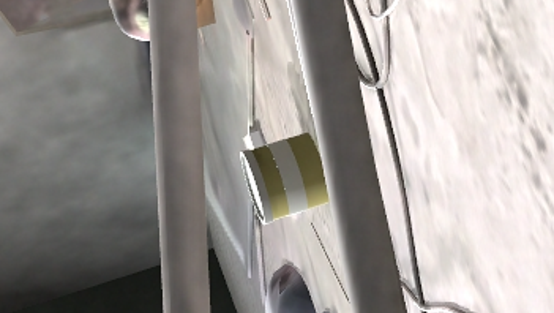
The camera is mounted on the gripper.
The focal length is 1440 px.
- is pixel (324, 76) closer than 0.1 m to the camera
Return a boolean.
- false
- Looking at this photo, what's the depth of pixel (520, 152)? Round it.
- about 1.8 m
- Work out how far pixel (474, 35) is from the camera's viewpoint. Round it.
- about 1.8 m
